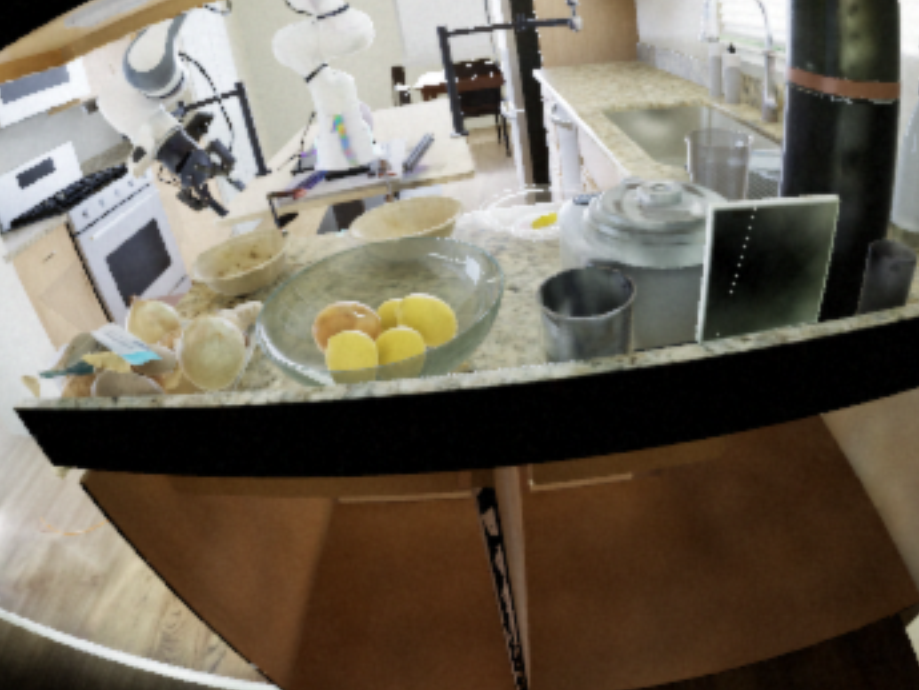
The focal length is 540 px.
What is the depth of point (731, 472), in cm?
127.4
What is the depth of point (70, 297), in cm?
205.0
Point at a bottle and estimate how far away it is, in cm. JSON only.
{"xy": [909, 230], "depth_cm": 64.1}
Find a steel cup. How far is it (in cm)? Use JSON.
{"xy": [600, 321], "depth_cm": 44.1}
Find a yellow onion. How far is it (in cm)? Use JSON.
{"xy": [217, 355], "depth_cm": 60.2}
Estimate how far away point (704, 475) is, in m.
1.292
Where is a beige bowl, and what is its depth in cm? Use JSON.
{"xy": [222, 262], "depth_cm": 99.2}
